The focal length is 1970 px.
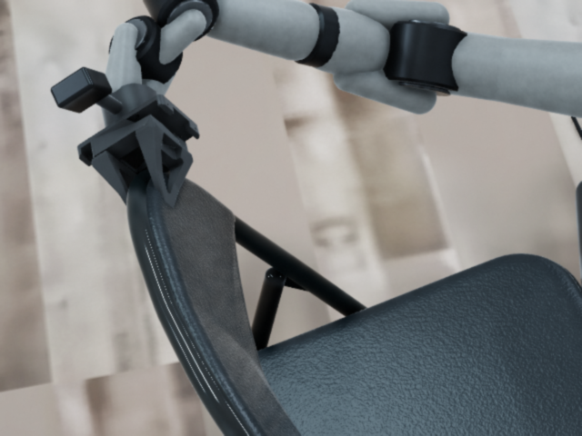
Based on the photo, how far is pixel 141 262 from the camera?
5.700 ft

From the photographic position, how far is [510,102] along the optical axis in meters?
2.046

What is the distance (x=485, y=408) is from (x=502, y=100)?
32.2 cm

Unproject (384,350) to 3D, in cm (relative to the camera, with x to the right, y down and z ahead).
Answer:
(10.0, 14.2, 212.3)

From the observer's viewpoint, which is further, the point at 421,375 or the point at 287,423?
the point at 421,375

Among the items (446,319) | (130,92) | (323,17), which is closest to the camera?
(130,92)

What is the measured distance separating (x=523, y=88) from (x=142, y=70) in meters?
0.397

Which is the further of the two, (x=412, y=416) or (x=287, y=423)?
(x=412, y=416)

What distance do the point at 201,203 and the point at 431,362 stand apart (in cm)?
35.3

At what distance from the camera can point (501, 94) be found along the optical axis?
2.040m

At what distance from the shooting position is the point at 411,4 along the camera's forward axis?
2.058 metres

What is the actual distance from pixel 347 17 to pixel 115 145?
317mm

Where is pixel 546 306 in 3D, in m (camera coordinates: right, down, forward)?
(0.276, 0.096, 2.130)

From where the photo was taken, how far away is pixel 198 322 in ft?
5.577

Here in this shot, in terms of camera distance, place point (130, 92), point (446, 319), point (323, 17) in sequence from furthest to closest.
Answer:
point (446, 319) → point (323, 17) → point (130, 92)

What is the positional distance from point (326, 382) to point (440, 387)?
0.122 m

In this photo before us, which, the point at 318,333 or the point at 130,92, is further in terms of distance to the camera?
the point at 318,333

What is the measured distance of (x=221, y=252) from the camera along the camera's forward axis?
188.5cm

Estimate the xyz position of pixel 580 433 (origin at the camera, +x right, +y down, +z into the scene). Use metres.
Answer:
(0.298, 0.222, 2.029)

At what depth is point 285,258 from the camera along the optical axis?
6.787 feet

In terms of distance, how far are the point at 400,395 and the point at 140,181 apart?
1.406ft

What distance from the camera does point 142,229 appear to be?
5.762 feet

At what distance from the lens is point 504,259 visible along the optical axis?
2178 mm
